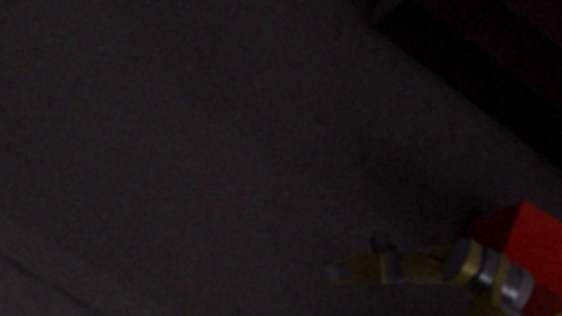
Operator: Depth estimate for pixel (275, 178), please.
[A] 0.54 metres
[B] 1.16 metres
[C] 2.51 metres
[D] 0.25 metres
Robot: [C]
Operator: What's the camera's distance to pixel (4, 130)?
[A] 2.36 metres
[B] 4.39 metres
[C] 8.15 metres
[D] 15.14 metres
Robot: [A]
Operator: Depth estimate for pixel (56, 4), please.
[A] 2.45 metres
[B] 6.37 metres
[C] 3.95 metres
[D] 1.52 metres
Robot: [A]
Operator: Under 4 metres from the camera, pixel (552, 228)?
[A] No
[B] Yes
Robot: [B]
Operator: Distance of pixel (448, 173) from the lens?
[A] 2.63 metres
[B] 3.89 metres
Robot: [A]
